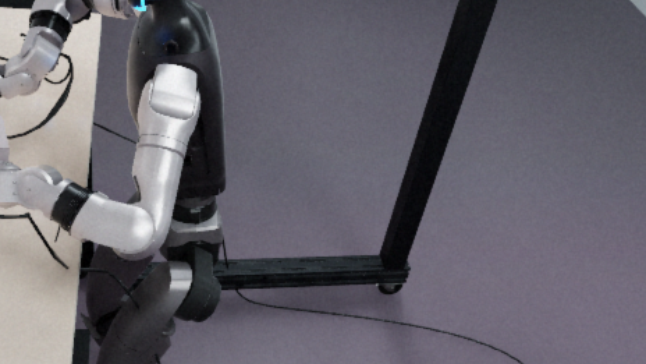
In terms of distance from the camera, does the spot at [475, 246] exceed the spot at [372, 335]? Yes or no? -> yes
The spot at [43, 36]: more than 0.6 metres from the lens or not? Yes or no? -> yes
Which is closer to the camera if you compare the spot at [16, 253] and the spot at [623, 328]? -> spot at [16, 253]
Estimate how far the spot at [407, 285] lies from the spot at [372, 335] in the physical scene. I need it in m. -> 0.25
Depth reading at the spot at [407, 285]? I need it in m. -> 2.36
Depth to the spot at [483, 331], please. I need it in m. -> 2.27
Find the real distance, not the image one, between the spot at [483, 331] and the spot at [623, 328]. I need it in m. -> 0.45
